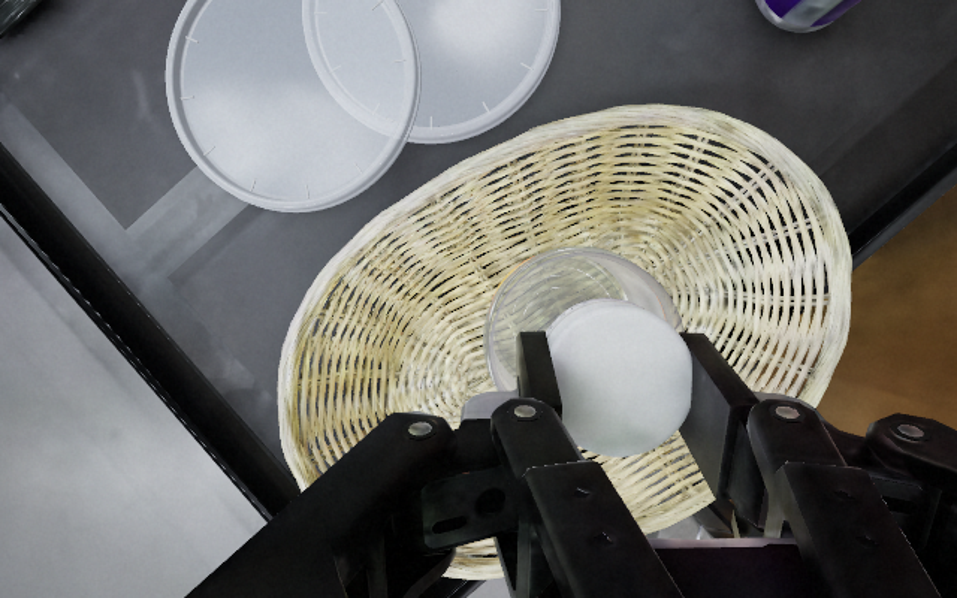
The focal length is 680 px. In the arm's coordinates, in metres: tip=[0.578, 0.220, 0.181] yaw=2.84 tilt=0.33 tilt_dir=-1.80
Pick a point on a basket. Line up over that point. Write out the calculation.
Basket: at (661, 233)
Where the gripper would land: (558, 328)
Gap right in the image ≈ 0.050 m
Gap up in the image ≈ 0.043 m
Image right, in the arm's axes = (cos(yaw), sin(yaw)) = (cos(2.84), sin(2.84)) = (-0.955, 0.297)
Image up, in the arm's axes = (-sin(yaw), cos(yaw)) = (-0.297, -0.955)
Move = gap right * image right + gap up * image up = 0.050 * (-0.955, 0.297) + 0.043 * (-0.297, -0.955) = (-0.061, -0.026) m
Target = tip + move = (0.578, 0.220) + (-0.061, -0.026) = (0.517, 0.194) m
Distance to move = sqrt((-0.061)^2 + (-0.026)^2) = 0.066 m
Already lined up (within 0.02 m)? 0.066 >= 0.02, so no
